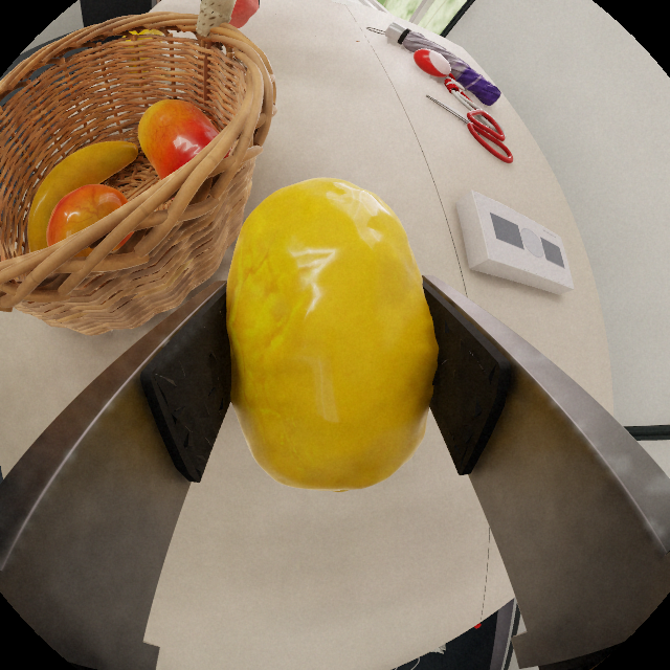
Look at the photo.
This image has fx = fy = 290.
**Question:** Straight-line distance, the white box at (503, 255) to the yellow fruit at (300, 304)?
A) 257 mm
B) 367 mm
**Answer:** A)

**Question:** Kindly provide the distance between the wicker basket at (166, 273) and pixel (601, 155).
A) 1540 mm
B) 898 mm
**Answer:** B)

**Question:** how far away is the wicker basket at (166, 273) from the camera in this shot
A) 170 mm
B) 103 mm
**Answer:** B)

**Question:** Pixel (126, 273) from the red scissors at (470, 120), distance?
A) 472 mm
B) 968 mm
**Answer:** A)

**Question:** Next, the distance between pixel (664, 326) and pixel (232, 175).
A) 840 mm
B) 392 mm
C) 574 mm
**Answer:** A)

